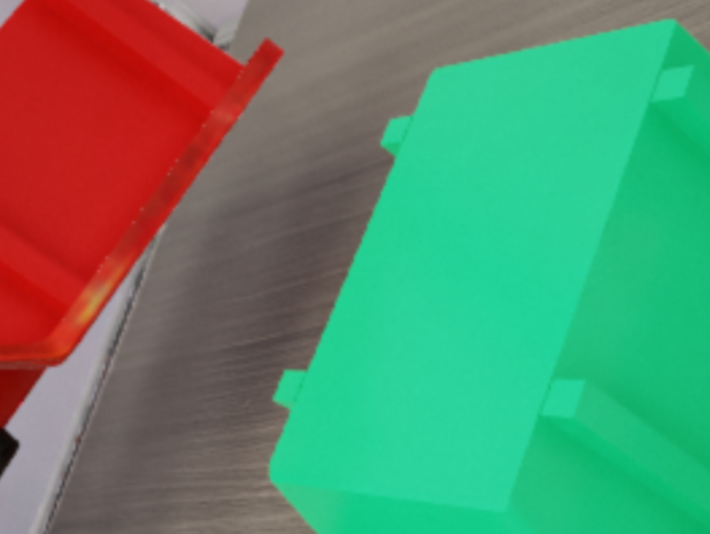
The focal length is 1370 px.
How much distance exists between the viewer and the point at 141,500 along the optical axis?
587mm

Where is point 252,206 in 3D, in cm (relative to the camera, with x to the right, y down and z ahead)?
(-4.7, -2.8, 64.8)

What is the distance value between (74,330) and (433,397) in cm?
12.9

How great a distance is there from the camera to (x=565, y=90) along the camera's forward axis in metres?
0.379

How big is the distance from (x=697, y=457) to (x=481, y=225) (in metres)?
0.086

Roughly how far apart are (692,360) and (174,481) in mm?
283

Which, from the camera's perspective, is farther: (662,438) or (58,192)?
(58,192)

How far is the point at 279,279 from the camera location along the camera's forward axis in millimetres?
597

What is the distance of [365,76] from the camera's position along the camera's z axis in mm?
633

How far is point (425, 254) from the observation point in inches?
15.26

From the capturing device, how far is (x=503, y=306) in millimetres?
351

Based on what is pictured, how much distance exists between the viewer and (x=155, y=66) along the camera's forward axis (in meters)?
0.470

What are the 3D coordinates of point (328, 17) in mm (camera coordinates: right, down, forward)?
(-13, -123, 690)

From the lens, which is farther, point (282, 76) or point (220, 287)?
point (282, 76)

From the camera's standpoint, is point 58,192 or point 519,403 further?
point 58,192

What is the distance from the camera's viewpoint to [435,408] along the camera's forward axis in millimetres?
350

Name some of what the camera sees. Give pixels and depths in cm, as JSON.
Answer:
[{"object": "green bin", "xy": [622, 424], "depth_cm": 32.3}]

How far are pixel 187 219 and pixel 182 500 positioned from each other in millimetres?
172
